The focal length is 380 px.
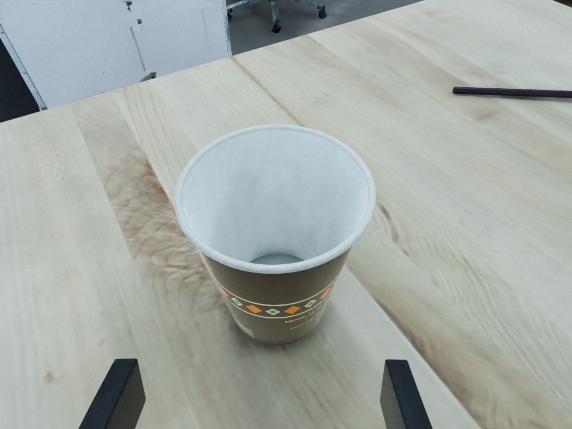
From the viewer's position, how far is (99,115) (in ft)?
1.27

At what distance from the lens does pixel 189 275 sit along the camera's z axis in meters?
0.27

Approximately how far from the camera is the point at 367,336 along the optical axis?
0.24 meters

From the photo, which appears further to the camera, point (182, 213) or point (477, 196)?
point (477, 196)

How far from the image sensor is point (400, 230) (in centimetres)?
28.9

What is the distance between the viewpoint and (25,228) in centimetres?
29.3

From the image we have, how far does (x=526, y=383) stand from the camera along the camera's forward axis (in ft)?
0.71

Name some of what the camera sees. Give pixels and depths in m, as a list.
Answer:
- thin dark rod (541, 94): 0.394 m
- brown paper coffee cup (289, 181): 0.221 m

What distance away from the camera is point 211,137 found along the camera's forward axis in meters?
0.36

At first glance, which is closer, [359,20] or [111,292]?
[111,292]

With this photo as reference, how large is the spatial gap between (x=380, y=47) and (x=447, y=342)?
373 mm

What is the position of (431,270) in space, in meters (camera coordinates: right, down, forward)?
(0.101, 0.039, 0.266)

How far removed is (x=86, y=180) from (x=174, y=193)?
79 mm

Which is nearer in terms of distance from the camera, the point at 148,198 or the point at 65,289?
the point at 65,289

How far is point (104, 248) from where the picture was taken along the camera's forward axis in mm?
280

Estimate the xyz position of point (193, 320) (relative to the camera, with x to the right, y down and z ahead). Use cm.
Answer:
(-5.9, 6.7, 24.3)

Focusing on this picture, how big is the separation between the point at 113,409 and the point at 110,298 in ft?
0.51

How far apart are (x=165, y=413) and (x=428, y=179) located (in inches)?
10.17
